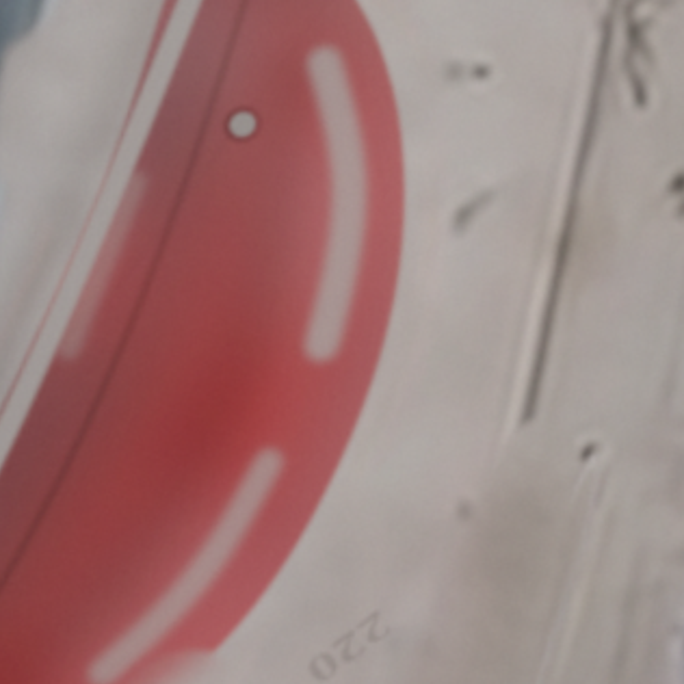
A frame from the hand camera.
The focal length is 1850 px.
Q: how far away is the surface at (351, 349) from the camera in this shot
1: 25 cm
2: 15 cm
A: 1
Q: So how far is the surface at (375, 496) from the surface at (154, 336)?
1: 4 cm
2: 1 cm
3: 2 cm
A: 1
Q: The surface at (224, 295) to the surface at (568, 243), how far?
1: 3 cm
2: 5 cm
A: 2
